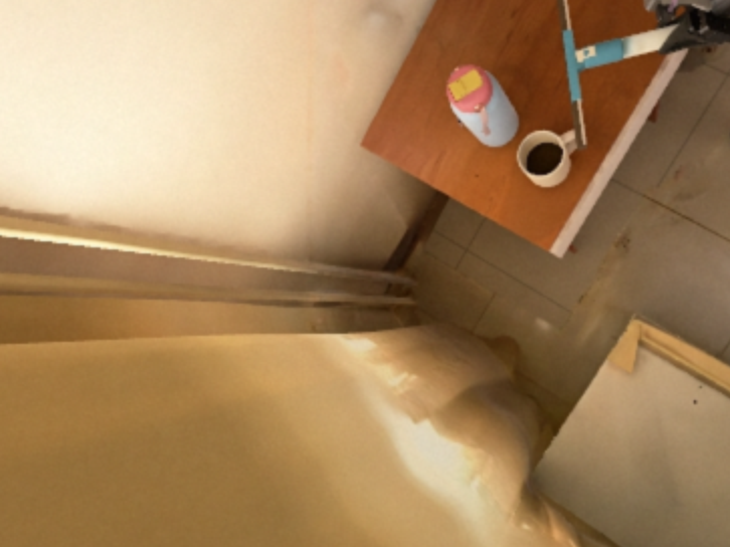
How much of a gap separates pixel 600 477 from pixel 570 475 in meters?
0.06

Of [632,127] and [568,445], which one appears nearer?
[632,127]

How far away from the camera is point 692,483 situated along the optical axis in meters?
1.29

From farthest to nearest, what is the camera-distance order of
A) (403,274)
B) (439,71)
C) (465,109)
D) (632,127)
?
(403,274) → (439,71) → (632,127) → (465,109)

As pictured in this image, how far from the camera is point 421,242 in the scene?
6.538ft

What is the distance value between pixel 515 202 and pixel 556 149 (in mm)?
121

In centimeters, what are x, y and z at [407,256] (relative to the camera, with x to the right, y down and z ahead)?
(12.6, -4.9, 195.3)

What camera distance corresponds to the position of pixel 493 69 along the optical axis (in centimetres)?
129.9

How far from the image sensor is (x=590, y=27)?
123.4 cm

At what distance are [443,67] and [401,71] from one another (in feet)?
0.29

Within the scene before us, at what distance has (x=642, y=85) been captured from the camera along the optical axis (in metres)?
1.19

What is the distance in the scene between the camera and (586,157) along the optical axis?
122.3 centimetres

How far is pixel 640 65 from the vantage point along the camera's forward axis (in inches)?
47.08

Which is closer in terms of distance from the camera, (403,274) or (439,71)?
(439,71)

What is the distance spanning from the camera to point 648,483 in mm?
1325

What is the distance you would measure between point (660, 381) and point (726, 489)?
0.799 feet

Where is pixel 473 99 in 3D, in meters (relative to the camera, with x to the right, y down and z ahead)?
(0.172, -0.272, 1.065)

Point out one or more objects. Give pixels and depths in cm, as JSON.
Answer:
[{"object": "white box", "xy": [688, 447], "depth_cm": 130.1}, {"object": "white coffee mug", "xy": [537, 155], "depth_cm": 122.2}]
